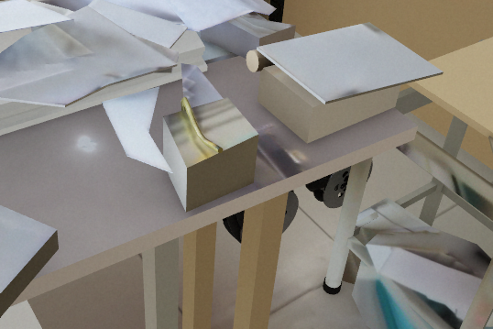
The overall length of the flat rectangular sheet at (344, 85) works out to 0.185 metres.
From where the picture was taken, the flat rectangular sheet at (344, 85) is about 0.576 metres away.
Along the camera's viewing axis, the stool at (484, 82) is 1.151 metres out.
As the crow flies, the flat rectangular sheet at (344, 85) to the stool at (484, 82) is 0.655 metres.
